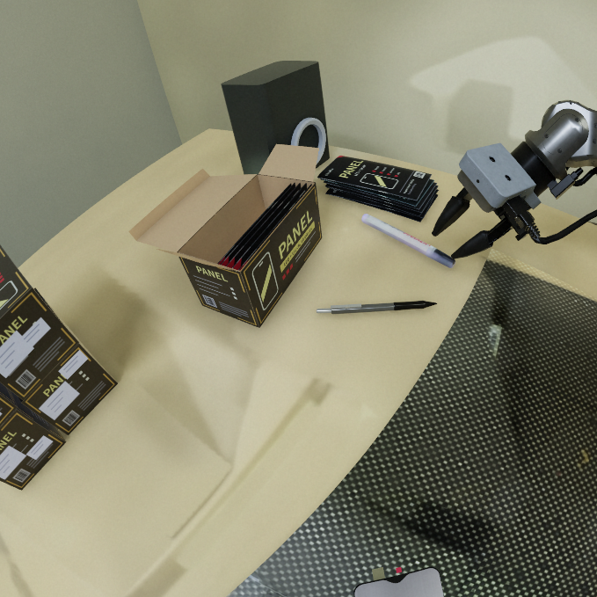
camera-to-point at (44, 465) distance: 314 millimetres
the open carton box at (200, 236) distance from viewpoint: 412 millimetres
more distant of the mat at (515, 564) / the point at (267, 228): the point at (267, 228)
